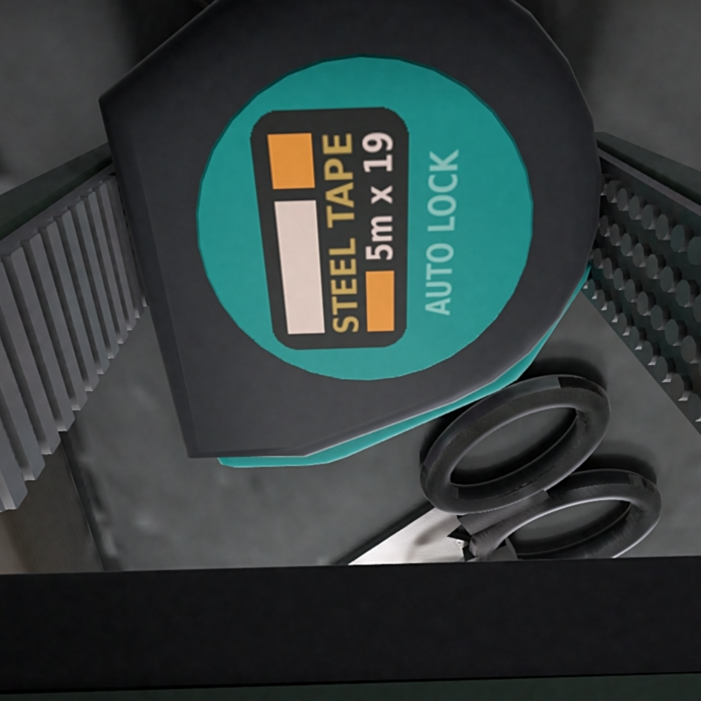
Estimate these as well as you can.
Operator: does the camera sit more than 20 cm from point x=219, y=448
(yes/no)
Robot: no
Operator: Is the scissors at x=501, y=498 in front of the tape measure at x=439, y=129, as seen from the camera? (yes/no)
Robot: no
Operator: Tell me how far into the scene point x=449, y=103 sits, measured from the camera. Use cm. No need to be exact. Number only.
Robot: 8
